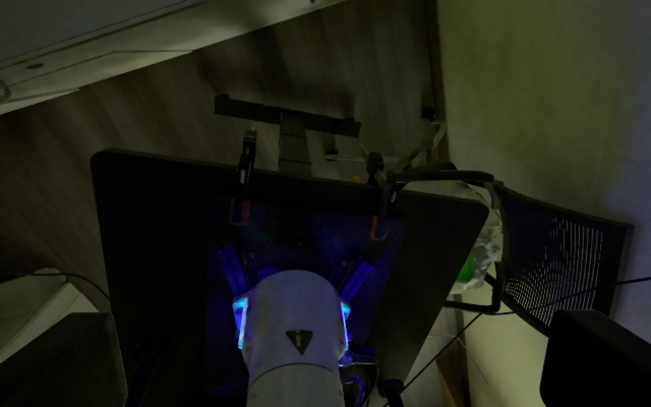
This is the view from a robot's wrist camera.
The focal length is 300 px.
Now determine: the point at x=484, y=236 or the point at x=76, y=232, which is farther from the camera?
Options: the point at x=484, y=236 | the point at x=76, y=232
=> the point at x=76, y=232
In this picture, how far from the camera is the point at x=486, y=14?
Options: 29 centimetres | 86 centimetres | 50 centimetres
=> 86 centimetres
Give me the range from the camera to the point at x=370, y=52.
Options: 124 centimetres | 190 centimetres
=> 124 centimetres
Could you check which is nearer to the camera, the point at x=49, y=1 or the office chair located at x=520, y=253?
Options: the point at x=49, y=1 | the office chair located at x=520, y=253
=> the point at x=49, y=1
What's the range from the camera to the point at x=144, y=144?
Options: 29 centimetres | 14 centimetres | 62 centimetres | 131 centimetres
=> 131 centimetres
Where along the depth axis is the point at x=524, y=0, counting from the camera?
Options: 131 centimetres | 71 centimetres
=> 71 centimetres
